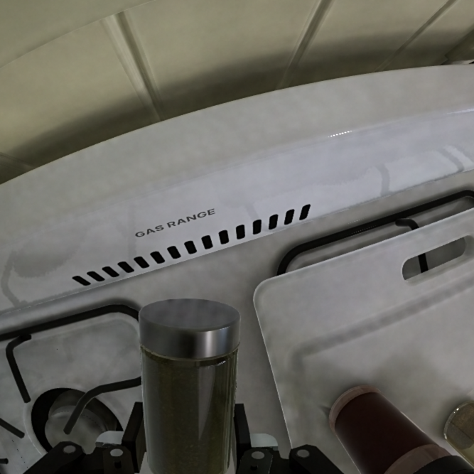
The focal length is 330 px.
Along the gripper's pointing direction, the burner grate at x=130, y=311 lies ahead of the fingertips by 0.085 metres.
For alignment with the burner grate at x=130, y=311, the direction of travel is left.
